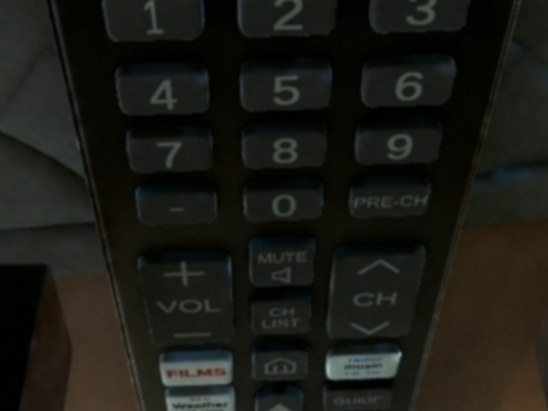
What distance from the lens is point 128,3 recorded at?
0.07 metres

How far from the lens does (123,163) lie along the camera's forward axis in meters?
0.09

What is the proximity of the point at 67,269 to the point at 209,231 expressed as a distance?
0.162 feet

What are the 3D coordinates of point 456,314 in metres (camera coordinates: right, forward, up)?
(0.034, 0.165, -0.020)

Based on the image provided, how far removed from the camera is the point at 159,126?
89 millimetres

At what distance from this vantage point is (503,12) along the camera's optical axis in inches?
3.15

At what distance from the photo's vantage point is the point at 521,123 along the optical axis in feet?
0.40

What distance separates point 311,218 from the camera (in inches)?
3.91

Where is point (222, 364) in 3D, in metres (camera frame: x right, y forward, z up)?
(-0.007, 0.124, -0.022)

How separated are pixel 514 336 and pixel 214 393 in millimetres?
68

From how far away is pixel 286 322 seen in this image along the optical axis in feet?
0.38

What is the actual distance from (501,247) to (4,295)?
0.277ft

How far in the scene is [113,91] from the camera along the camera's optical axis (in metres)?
0.09

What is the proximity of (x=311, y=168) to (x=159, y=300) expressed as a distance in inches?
1.14

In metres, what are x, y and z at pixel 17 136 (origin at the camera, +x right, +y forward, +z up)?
(-0.037, 0.125, 0.010)

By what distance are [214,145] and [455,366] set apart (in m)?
0.10

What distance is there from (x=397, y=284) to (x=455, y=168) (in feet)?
0.07

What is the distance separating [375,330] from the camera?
11.9 cm
